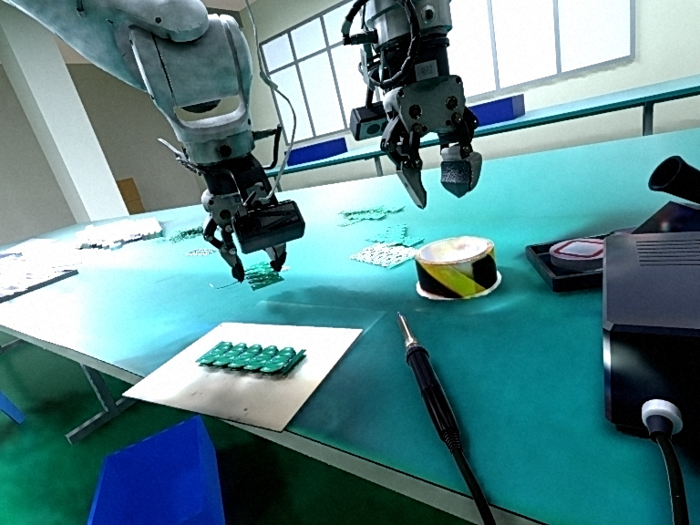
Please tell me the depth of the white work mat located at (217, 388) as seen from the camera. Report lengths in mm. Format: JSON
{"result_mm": 350}
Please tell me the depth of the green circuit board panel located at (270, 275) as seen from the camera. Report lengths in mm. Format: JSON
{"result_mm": 483}
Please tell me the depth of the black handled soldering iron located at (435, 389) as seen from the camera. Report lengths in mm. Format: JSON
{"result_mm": 260}
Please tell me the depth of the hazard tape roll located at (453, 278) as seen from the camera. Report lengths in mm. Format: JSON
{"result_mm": 401}
